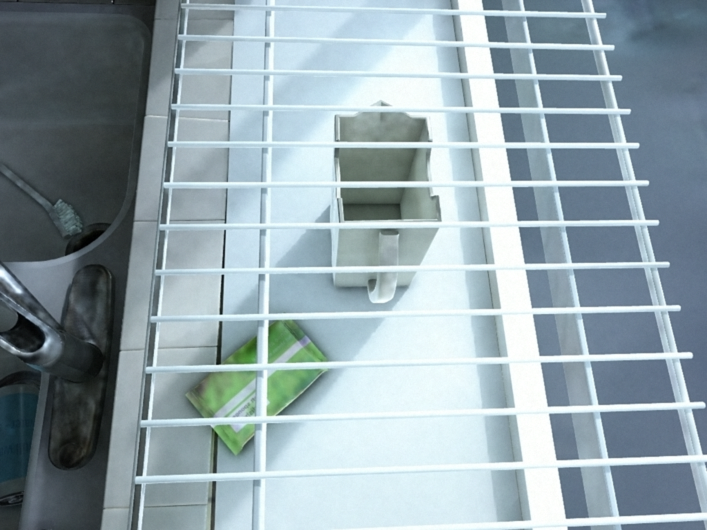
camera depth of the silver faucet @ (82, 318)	26.7 inches
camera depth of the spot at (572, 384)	11.7 inches
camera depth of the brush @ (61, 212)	38.8 inches
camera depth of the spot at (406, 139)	21.4 inches
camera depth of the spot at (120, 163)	41.3 inches
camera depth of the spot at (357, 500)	21.8 inches
